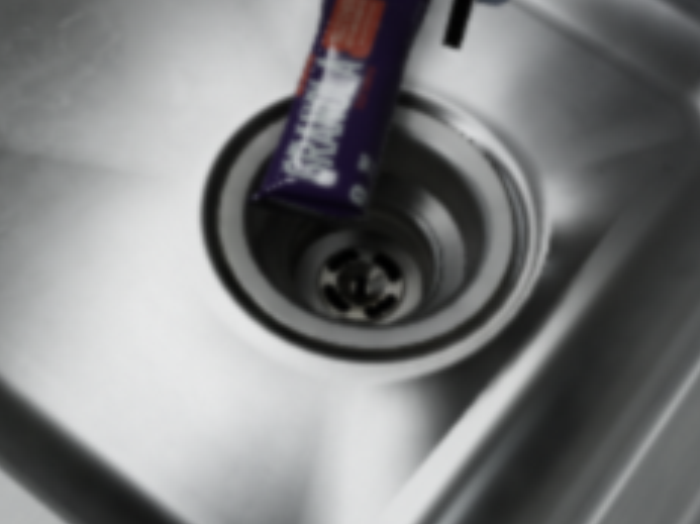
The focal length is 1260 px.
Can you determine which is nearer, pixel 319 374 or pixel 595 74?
pixel 319 374

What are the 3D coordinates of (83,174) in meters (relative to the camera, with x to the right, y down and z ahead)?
(-0.099, -0.033, 0.476)

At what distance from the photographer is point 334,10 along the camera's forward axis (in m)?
0.505

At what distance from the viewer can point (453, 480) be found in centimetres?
41.9

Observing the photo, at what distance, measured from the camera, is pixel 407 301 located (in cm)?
52.3

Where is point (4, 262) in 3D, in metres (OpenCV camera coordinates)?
(-0.120, 0.000, 0.451)

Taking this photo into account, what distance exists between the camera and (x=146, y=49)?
1.669ft

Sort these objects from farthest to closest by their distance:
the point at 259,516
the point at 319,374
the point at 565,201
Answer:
1. the point at 565,201
2. the point at 319,374
3. the point at 259,516

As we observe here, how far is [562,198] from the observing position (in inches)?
19.23

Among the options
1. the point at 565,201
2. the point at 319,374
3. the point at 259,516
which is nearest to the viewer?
the point at 259,516

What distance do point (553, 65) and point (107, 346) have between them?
216 millimetres

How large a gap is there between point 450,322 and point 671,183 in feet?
0.357

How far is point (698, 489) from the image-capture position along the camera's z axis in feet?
0.968

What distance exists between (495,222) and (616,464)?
0.645 ft

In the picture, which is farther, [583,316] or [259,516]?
[583,316]

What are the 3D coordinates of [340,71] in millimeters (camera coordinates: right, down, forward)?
(-3, -74, 491)

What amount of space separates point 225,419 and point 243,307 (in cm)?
4.5

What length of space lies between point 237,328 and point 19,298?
7.5cm

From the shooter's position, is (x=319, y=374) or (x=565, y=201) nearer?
(x=319, y=374)

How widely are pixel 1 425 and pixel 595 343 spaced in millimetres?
201

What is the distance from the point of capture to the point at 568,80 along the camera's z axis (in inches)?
20.33

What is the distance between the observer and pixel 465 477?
419mm

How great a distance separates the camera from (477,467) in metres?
0.420
